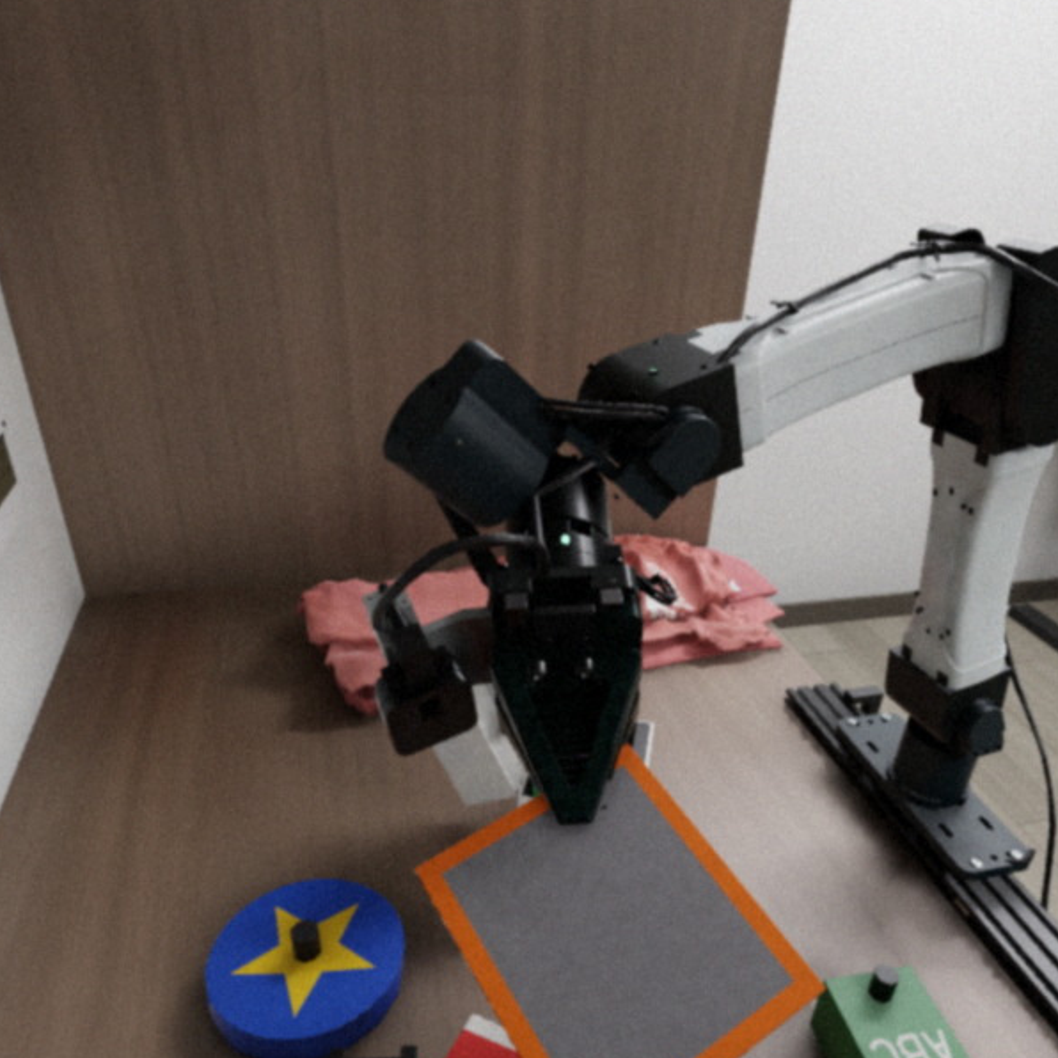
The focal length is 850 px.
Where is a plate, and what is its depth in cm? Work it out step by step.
Pixel: (687, 986)
Edges: (500, 1024), (717, 853)
Apparent span = √((717 - 500)² + (1024 - 853)²) = 276 px
True span ≈ 10.4 cm
Depth = focal length · true span / apparent span = 850 · 10.4 / 276 = 32.0 cm
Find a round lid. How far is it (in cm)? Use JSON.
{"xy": [315, 970], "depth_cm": 57.6}
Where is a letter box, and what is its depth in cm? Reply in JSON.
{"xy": [884, 1050], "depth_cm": 53.2}
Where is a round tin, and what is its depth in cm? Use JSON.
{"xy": [341, 1037], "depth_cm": 55.1}
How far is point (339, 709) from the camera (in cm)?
86.7
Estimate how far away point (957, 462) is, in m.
0.565
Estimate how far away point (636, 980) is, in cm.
31.2
